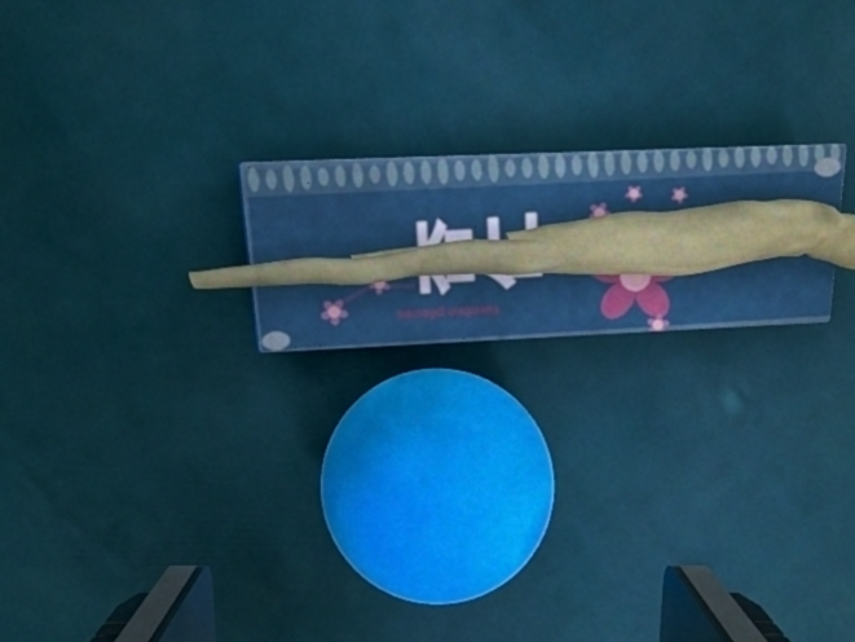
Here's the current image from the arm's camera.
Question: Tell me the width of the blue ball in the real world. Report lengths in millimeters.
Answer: 59 millimeters.

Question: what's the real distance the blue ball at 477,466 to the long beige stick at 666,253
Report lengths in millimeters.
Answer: 72 millimeters.

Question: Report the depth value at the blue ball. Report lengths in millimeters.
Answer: 189 millimeters.

